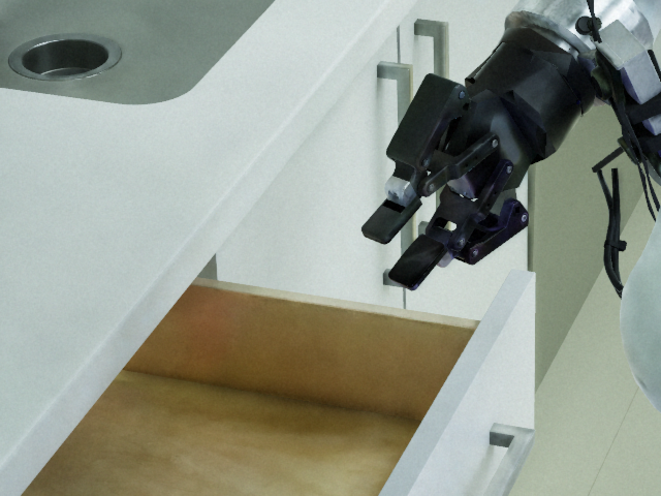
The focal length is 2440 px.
Input: Estimate the camera's range to the point at 311,162. Report lengths in cm. Round it. Digits only.
Output: 213
Input: How much further from the camera does the point at 546,285 appear to be than the point at 636,66? Report lengths in cm. Round it. Digits only.
Output: 152
Input: Can you tell me whether the point at 66,345 or the point at 494,288 is closer to the camera?
Output: point at 66,345
Input: Range to the point at 66,372? Report lengths in cm. Round it. Digits only.
Output: 166
Input: depth from camera for the point at 461,123
Report lengths in cm. Round it. Digits only.
Output: 154
Input: The point at 66,345 is how far from the point at 66,372? Report lengths in cm. Round it. Digits only.
Output: 4
